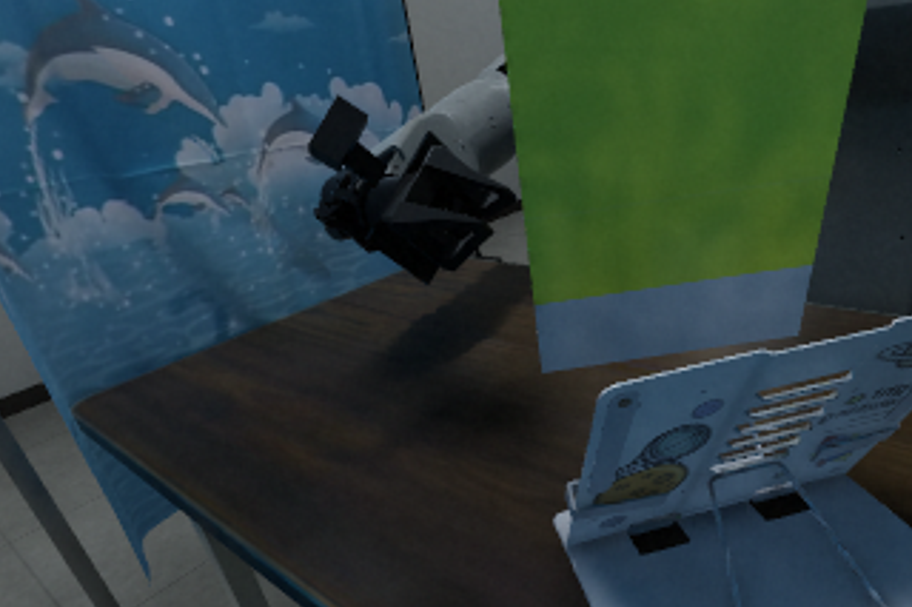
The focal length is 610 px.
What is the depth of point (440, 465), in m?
0.515
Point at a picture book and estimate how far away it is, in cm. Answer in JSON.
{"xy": [639, 106], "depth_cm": 29.3}
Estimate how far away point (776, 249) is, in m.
0.347
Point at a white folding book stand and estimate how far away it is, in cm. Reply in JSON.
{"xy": [856, 585], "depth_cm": 35.6}
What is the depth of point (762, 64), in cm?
28.6
